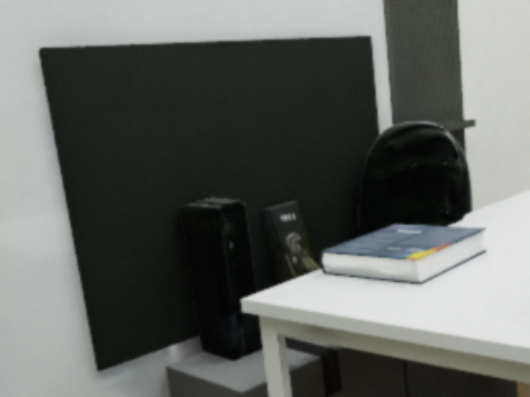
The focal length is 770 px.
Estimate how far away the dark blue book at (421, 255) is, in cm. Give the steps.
Physical size ≈ 28.8 cm
Endpoints: (320, 255), (478, 255)
Size in the image = 478 - 320 = 158 px
Distance from the camera = focal length · physical size / size in the image = 770 · 28.8 / 158 = 140.4 cm
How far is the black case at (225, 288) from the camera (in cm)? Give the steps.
Physical size ≈ 33.2 cm
Endpoints: (211, 198), (236, 358)
Size in the image = √((236 - 211)² + (358 - 198)²) = 162 px
Distance from the camera = focal length · physical size / size in the image = 770 · 33.2 / 162 = 157.8 cm
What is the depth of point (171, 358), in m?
1.617
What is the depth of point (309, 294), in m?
1.256
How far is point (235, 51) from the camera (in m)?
1.645
